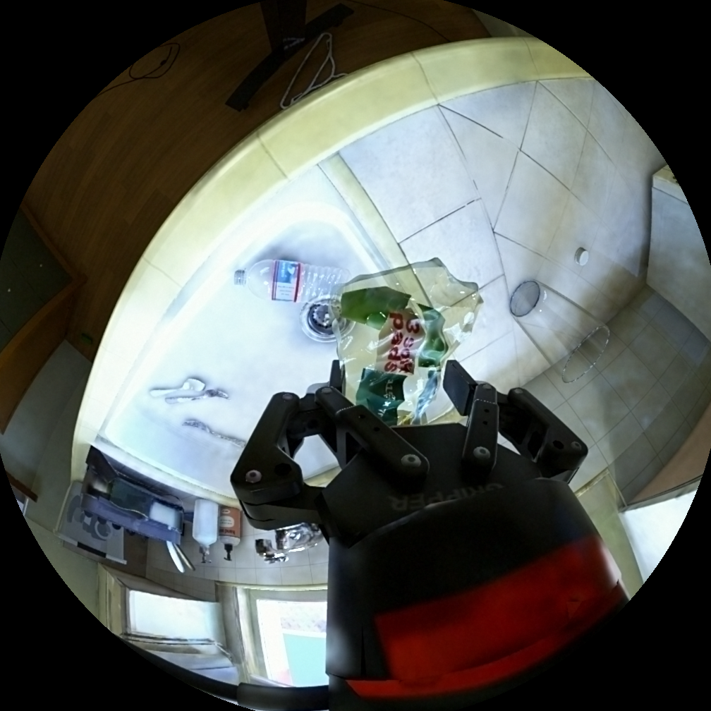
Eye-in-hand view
What is the depth value of the clear plastic bottle at (292, 275)? Use a full sentence.
Answer: The camera is separated from the clear plastic bottle at (292, 275) by 355 mm.
Estimate the true distance between the tap spout at (266, 547) and the clear drinking glass at (567, 336). Use a full sentence.
Answer: A string stretched from the tap spout at (266, 547) to the clear drinking glass at (567, 336) would measure 474 mm.
How far away from the viewer does the tap spout at (266, 547) sit? Use a full sentence.
Answer: The tap spout at (266, 547) has a depth from the camera of 283 mm.
